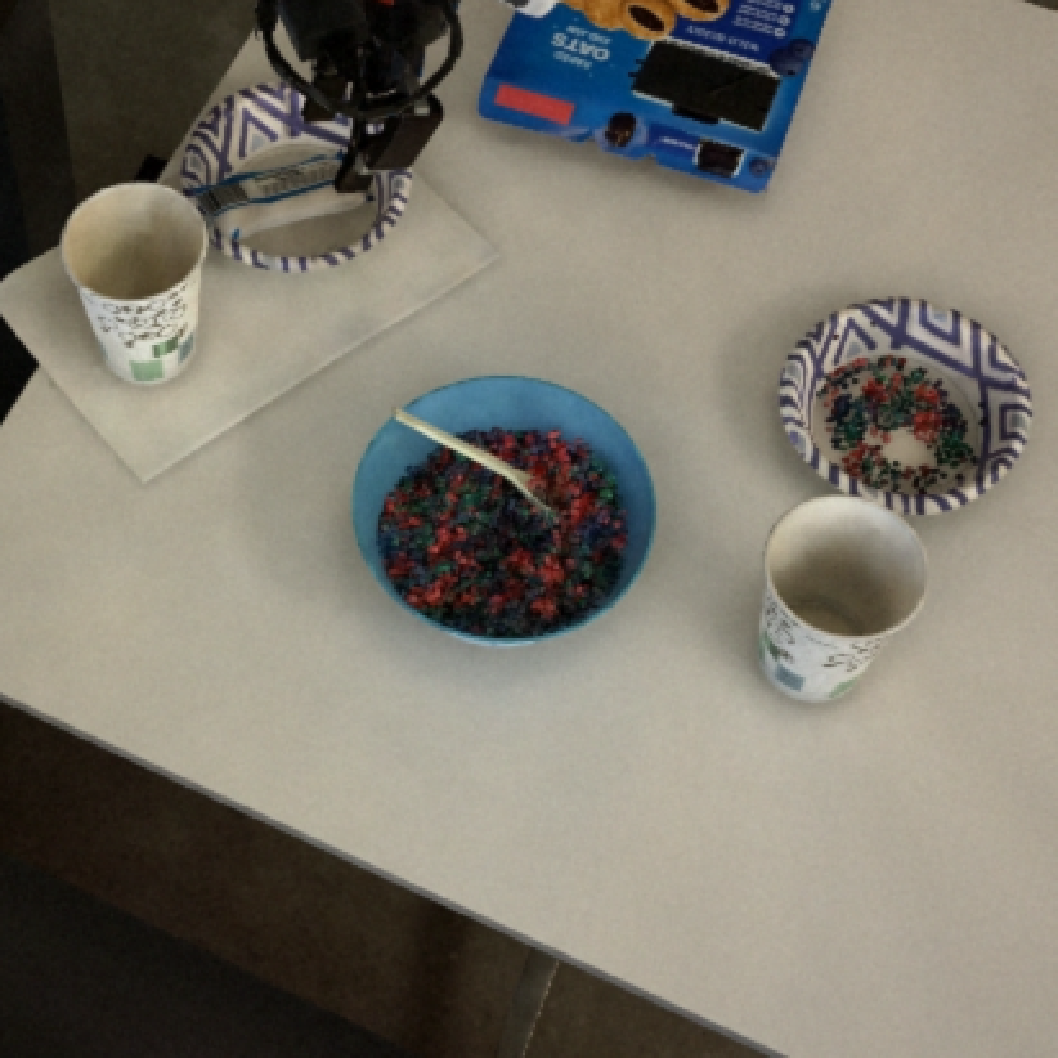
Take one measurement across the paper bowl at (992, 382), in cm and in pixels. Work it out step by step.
Physical size: about 14.5 cm
Edges: (803, 336), (1006, 471)
Size in the image = sqrt((1006 - 803)^2 + (471 - 336)^2) = 244 px
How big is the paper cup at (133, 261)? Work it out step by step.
Physical size: about 13.2 cm
Edges: (133, 182), (133, 382)
Size in the image = 382 - 182 = 200 px
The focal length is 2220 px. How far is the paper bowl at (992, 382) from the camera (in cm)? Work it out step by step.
Depth = focal length * physical size / size in the image = 2220 * 14.5 / 244 = 131.9 cm
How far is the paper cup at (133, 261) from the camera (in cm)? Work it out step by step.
Depth = focal length * physical size / size in the image = 2220 * 13.2 / 200 = 146.5 cm
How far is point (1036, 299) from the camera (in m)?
1.416
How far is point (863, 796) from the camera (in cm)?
125.4
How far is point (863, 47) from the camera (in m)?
1.527
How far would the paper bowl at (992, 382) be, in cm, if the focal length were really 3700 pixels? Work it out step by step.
Depth = focal length * physical size / size in the image = 3700 * 14.5 / 244 = 219.9 cm
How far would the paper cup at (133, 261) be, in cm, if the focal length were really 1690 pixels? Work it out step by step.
Depth = focal length * physical size / size in the image = 1690 * 13.2 / 200 = 111.5 cm
